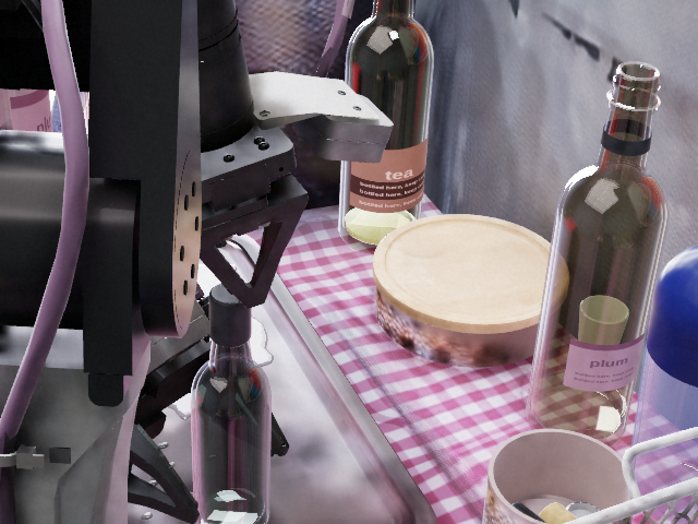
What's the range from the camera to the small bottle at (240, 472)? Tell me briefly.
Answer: The small bottle at (240, 472) sits about 78.7 cm away.
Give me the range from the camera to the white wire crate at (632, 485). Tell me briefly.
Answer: I'd estimate 71.6 cm.
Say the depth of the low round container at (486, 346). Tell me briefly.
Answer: Approximately 98.7 cm.
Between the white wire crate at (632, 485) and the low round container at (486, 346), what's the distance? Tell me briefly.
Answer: Straight line: 28.2 cm.
